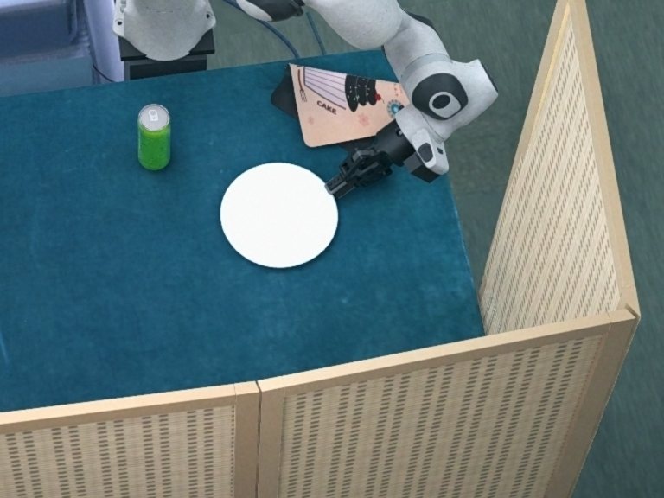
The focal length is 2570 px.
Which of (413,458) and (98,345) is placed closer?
(413,458)

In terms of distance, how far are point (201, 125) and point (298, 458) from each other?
1.162 m

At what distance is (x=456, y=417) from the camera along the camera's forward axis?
140.05 inches

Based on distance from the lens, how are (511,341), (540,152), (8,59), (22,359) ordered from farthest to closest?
1. (8,59)
2. (22,359)
3. (540,152)
4. (511,341)

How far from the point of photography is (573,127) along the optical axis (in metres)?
3.666

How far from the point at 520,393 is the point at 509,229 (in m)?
0.666

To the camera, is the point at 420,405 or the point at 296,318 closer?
the point at 420,405

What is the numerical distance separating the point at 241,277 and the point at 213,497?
882 mm

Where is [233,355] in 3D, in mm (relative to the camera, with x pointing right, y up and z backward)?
(-168, -182, -4387)

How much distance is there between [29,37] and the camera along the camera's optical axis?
15.543 ft

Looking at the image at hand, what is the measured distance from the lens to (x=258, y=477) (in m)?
3.558

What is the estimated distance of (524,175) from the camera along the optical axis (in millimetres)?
4021

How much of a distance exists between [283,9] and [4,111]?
28.13 inches

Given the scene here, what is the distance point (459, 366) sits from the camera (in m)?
3.388

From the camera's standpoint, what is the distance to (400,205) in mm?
4536

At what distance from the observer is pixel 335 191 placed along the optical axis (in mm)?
4488

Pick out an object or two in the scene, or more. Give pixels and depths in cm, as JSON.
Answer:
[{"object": "green can", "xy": [151, 150], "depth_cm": 446.4}, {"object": "white plate", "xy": [284, 219], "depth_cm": 450.8}]

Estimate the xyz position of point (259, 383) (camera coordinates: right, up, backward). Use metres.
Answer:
(-0.092, -0.172, -3.284)
